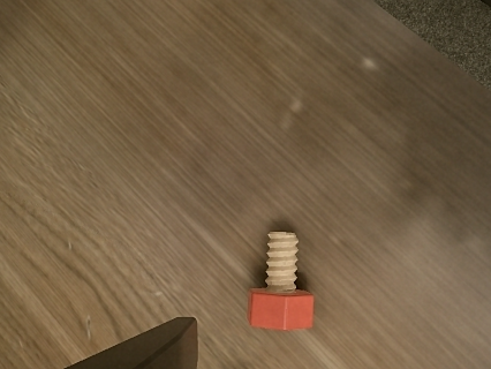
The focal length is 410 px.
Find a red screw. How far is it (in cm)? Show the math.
Position in the image: (291, 314)
Edge pixels: (280, 232), (280, 329)
Size in the image = 329 - 232 = 97 px
Actual size ≈ 3.6 cm
Depth = focal length · actual size / size in the image = 410 · 3.6 / 97 = 15.2 cm
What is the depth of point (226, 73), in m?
0.174
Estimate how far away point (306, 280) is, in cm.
17.0
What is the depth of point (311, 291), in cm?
16.9
